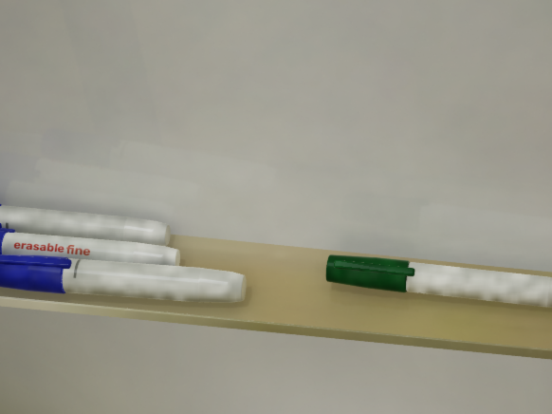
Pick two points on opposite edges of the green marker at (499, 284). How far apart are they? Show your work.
True span ≈ 1.6 cm
Endpoints: (498, 301), (501, 271)
Span in the image = sqrt((501 - 498)^2 + (301 - 271)^2) = 30 px
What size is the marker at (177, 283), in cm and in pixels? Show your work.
True span ≈ 9.9 cm
Endpoints: (61, 275), (245, 288)
Span in the image = sqrt((245 - 61)^2 + (288 - 275)^2) = 184 px
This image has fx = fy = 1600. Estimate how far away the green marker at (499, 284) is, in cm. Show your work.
Distance from the camera = focal length * true span / span in the image = 1600 * 1.6 / 30 = 85.3 cm
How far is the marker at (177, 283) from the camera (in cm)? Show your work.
Distance from the camera = focal length * true span / span in the image = 1600 * 9.9 / 184 = 86.1 cm
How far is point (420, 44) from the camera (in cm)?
75.2
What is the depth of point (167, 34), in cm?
78.0
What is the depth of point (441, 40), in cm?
74.8
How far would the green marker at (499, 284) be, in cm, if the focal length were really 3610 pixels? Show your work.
Distance from the camera = focal length * true span / span in the image = 3610 * 1.6 / 30 = 192.5 cm
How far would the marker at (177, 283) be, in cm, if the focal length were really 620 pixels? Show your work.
Distance from the camera = focal length * true span / span in the image = 620 * 9.9 / 184 = 33.4 cm
